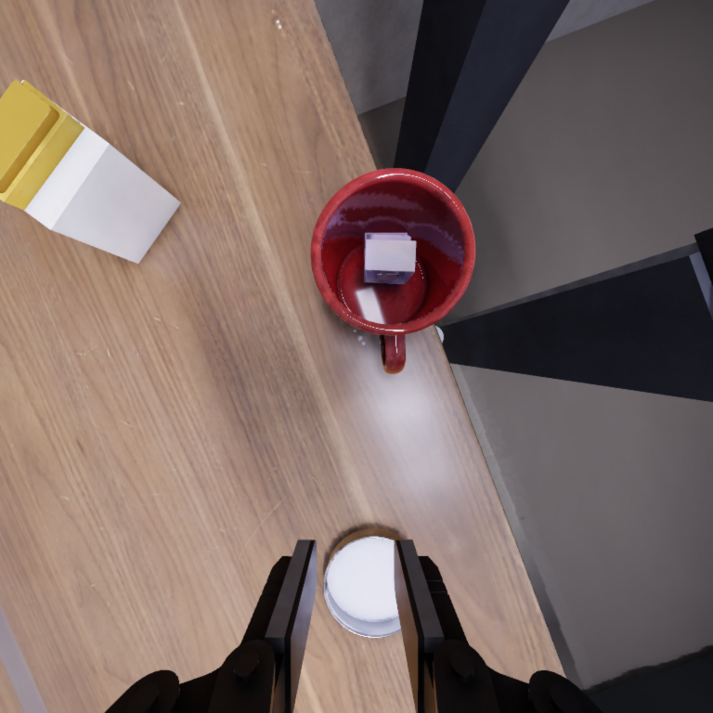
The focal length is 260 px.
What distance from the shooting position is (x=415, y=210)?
169 mm

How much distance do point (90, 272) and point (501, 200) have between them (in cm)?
131.4

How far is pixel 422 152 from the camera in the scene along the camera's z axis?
0.583 m

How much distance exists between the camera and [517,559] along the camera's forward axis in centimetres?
23.0

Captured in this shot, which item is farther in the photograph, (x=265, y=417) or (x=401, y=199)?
(x=265, y=417)

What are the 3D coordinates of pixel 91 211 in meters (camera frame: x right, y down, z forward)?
(-0.178, -0.097, 0.175)

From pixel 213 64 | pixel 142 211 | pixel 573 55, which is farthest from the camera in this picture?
pixel 573 55

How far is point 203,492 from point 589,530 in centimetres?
154.3

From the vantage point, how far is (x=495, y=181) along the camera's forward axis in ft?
3.513

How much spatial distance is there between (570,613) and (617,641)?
234 mm

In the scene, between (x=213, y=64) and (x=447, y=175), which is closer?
(x=213, y=64)

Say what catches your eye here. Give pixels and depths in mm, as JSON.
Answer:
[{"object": "purple toy brick", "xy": [394, 265], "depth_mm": 164}, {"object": "white block", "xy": [115, 196], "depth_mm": 181}, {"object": "red cup", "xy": [380, 307], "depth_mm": 220}]

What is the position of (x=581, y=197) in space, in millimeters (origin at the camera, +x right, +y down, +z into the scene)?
(922, -652, 1067)

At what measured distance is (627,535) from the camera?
1099 mm

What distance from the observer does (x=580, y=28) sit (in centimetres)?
104.9

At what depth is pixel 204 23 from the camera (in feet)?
0.730

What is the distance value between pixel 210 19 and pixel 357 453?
39.4 cm

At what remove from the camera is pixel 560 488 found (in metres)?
1.099
